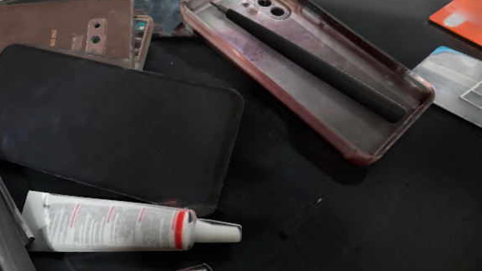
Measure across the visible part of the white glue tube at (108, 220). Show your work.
True span ≈ 2.4 cm
Opposite edges: (106, 251), (110, 200)
Apparent span = √((110 - 106)² + (251 - 200)²) = 51 px
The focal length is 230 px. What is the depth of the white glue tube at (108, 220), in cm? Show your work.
Distance from the camera = focal length × true span / apparent span = 230 × 2.4 / 51 = 10.8 cm
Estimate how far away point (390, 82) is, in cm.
15.9
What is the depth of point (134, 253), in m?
0.12
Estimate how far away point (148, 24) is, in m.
0.16
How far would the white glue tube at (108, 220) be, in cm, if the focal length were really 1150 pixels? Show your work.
Distance from the camera = focal length × true span / apparent span = 1150 × 2.4 / 51 = 54.1 cm
